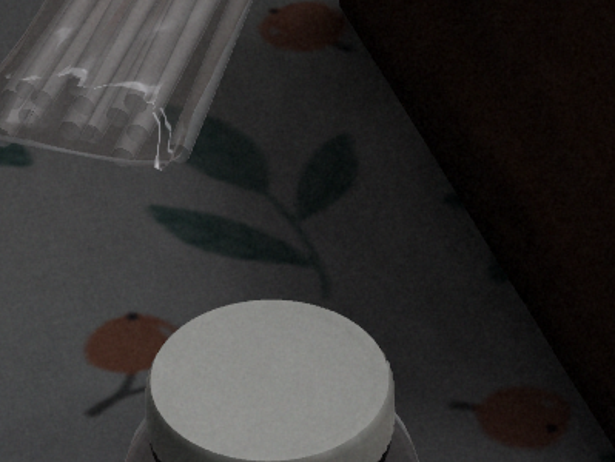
Question: I want to know how far the point at (387, 123) is from the point at (381, 211). (in meters)
Answer: About 0.037m.

Question: Find the distance between the point at (381, 211) and the camera. (in meters)
Answer: Looks like 0.948m.

Question: Is the point at (128, 168) less than 1.3m from the camera? Reply YES or NO.
Answer: YES

Question: What's the distance between the point at (128, 168) and the point at (309, 398), in meters?
Answer: approx 0.188m

Question: How far do you reckon the point at (211, 173) is from the point at (104, 213), in meters?
Answer: The distance is about 0.032m.

Question: Looking at this photo, what's the depth of the point at (104, 213), in meters?
Answer: About 0.948m from the camera.

Question: camera to the point at (73, 348) distance pls
(in meters)
Answer: Estimated at 0.908m.

Question: Estimate the distance from the camera to the point at (309, 398). (in meters)
Answer: 0.788m from the camera.

